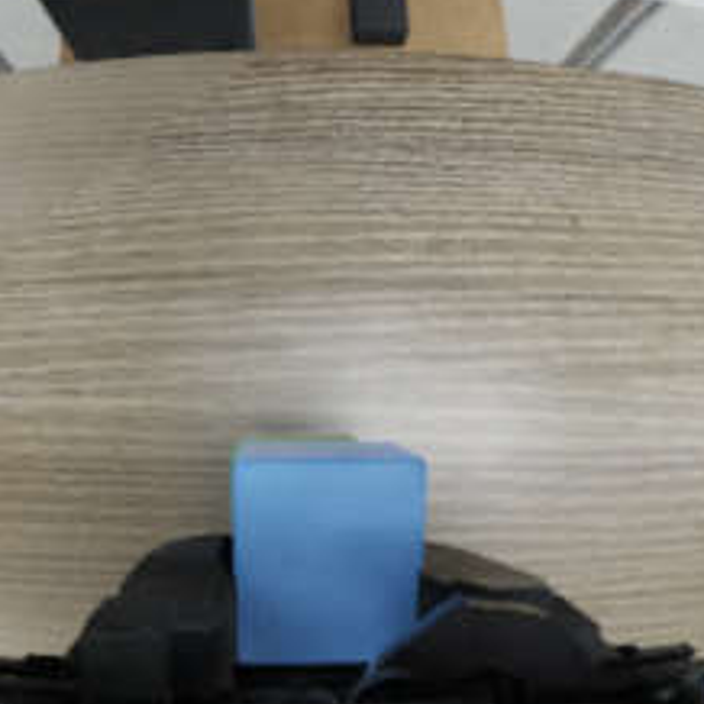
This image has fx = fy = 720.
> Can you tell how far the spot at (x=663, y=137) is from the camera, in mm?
Approx. 188 millimetres
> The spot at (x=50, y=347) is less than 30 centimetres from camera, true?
Yes
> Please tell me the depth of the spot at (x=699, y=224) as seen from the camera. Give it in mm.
Approx. 188 millimetres
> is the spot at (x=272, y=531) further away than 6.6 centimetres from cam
Yes
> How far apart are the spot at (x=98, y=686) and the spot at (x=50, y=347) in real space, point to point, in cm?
Approx. 11.7 centimetres
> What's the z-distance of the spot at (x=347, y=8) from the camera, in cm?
Approx. 74.3 centimetres
